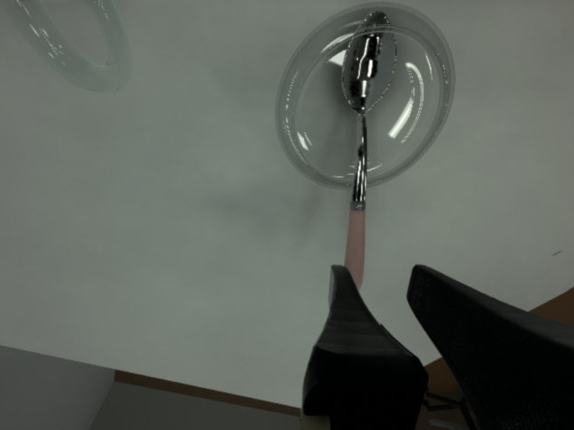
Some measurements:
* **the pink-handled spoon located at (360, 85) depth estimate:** 0.126 meters
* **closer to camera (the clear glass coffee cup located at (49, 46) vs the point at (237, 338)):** the clear glass coffee cup located at (49, 46)
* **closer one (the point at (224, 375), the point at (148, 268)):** the point at (148, 268)
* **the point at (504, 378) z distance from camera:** 0.073 meters
